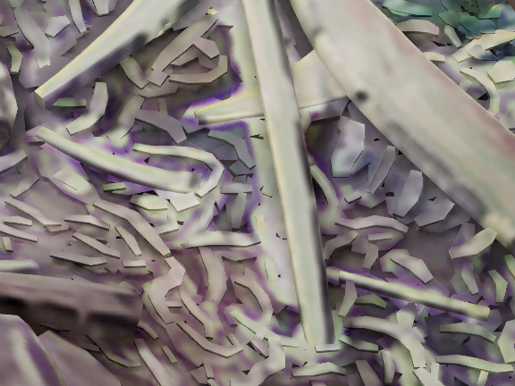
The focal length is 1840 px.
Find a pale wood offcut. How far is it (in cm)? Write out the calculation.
Pixel: (406, 91)
Opposite edges: (425, 175), (485, 109)
Apparent span = √((485 − 425)² + (175 − 109)²) = 89 px
Physical span ≈ 3.1 cm
Distance = focal length × physical span / apparent span = 1840 × 3.1 / 89 = 64.1 cm
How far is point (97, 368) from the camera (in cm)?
49.8
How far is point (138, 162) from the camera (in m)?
0.623
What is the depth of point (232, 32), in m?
0.645
